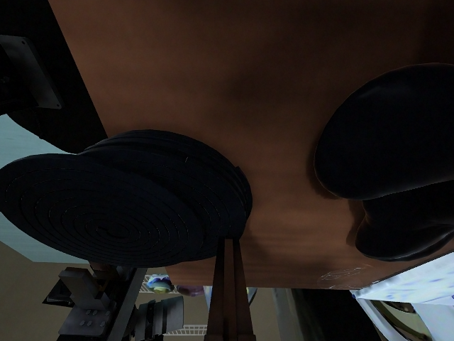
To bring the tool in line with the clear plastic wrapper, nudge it right.
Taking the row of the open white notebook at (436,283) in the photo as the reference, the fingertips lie above it.
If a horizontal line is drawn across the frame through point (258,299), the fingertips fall above it.
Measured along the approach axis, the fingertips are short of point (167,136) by 0.6 centimeters.
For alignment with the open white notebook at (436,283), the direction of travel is right.
